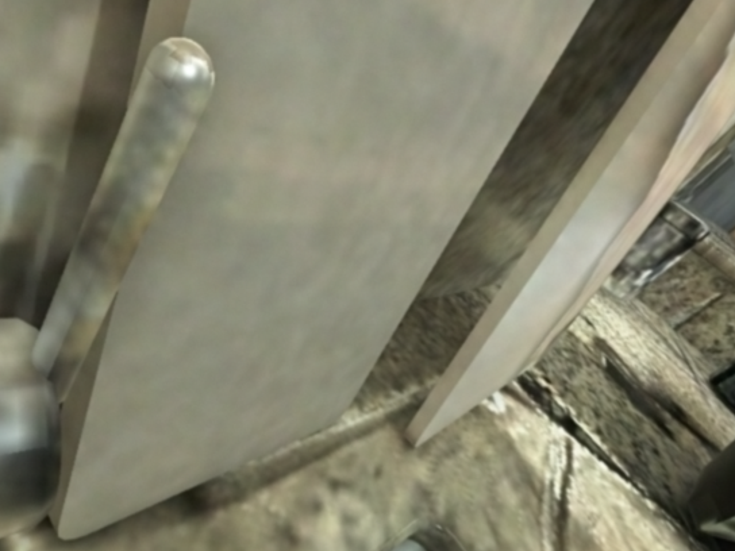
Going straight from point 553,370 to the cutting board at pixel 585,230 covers 22.2 centimetres.
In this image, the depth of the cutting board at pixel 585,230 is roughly 24.0 centimetres.
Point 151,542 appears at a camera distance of 15.1 centimetres.
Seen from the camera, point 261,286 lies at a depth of 13.1 centimetres.
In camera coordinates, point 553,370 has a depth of 43.0 centimetres.
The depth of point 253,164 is 10.5 centimetres.
